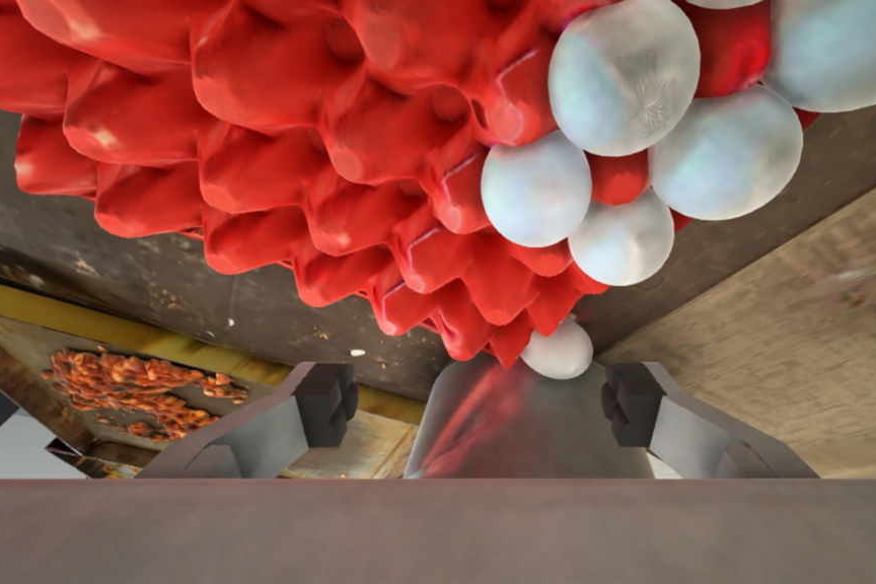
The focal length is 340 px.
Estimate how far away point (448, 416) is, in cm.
25.9
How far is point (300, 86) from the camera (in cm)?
13.2
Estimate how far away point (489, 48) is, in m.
0.12
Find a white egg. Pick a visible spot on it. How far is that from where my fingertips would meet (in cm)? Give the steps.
Where the fingertips would meet: at (479, 378), depth ≈ 10.8 cm
White egg: at (637, 94), depth ≈ 9.3 cm
Ahead = object depth − fingertip depth = 9.3 − 10.8 = -1.5 cm
Right of the fingertips ≈ 4.2 cm
Down from the fingertips ≈ -8.0 cm
Total distance = √(ahead² + right² + down²) = √((-1.5)² + 4.2² + (-8.0)²) = 9.2 cm
